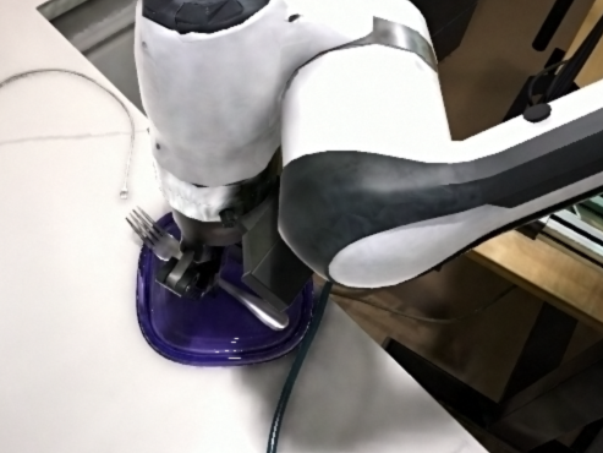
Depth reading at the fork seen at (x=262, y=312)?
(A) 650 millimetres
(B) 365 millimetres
A
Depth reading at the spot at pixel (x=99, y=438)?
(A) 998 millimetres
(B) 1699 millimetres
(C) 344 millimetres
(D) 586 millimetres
D
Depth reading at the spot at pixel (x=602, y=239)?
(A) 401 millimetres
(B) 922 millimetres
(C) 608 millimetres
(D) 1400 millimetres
B
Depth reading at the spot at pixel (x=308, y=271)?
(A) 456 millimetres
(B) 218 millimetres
A
